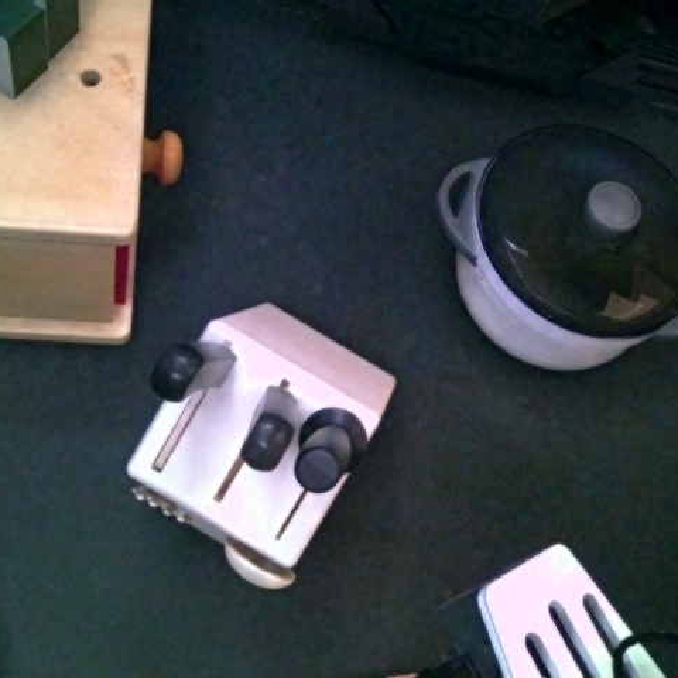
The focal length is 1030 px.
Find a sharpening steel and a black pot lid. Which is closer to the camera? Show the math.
Sharpening steel: at (334, 454), depth ≈ 30.9 cm
Black pot lid: at (610, 215), depth ≈ 48.2 cm
Comparison: 30.9 < 48.2
Answer: sharpening steel
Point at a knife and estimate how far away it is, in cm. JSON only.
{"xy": [213, 367], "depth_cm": 33.1}
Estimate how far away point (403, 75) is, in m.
0.60
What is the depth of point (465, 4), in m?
0.59
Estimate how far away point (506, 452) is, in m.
0.52
